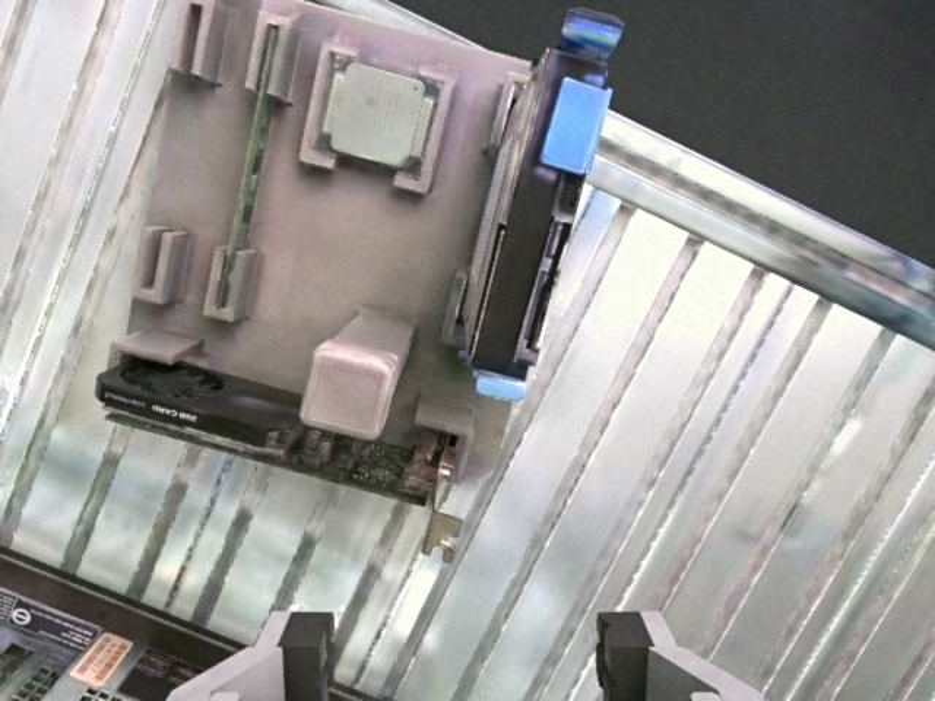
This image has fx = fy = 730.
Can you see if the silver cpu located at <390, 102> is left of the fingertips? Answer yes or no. yes
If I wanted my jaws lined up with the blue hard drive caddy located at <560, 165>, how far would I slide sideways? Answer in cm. 2.9 to the right
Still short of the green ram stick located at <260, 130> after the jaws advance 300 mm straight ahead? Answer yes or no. no
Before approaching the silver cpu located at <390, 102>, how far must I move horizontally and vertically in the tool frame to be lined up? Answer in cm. 3.7 to the left; 15.3 up
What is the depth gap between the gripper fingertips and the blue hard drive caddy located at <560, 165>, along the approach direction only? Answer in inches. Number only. 2.6
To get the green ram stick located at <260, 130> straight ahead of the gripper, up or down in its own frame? up
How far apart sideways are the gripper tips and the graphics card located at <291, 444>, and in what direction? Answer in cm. 8.0 to the left
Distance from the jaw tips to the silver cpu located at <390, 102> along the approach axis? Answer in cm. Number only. 20.7
